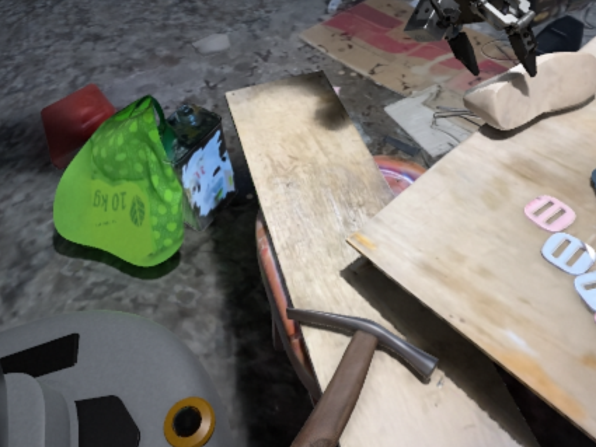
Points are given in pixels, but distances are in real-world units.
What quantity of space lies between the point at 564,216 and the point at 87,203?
100.8cm

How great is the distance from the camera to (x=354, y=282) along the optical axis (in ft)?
1.837

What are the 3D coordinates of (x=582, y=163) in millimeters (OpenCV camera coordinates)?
(319, -68, 547)

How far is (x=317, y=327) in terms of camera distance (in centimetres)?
52.7

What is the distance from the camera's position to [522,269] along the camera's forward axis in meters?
0.470

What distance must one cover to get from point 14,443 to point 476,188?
2.090 ft

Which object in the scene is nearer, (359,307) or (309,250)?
(359,307)

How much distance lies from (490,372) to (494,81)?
1.065ft

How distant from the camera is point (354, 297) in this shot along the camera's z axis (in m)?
0.548

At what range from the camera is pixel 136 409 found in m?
0.709

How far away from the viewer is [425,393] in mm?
478

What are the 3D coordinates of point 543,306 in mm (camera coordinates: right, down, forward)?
(221, 74, 445)

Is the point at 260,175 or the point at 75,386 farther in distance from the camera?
the point at 75,386

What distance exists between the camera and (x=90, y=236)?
1.168 meters

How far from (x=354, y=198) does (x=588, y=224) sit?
0.265m

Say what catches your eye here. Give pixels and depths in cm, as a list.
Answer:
- light blue buckle (549, 248): 47.7 cm
- green bag (100, 196): 115.1 cm

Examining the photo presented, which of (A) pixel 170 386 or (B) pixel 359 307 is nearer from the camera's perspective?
(B) pixel 359 307

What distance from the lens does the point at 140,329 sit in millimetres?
801
